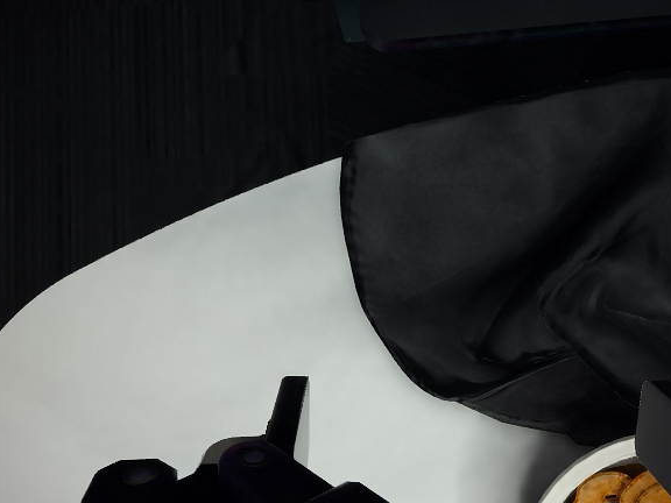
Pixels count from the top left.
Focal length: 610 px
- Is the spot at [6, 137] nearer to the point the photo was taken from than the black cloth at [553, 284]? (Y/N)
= N
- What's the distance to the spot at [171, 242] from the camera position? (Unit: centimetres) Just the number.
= 40.2
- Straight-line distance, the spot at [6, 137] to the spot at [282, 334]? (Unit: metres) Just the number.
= 1.083
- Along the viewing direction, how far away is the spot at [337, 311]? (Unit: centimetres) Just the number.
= 38.5
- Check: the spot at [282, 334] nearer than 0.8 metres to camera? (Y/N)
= Y
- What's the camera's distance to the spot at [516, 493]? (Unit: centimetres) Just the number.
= 36.3
